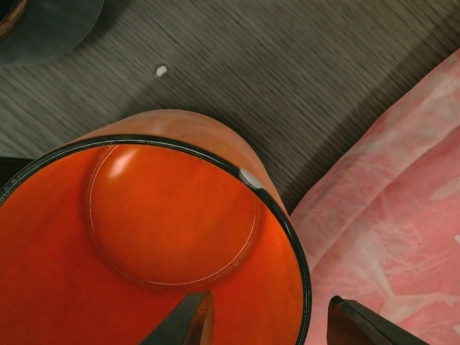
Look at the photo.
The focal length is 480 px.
measured fingertip distance to point <123, 196> - 11 cm
measured fingertip distance to point <373, 115> - 12 cm
measured fingertip distance to point <163, 95> - 12 cm
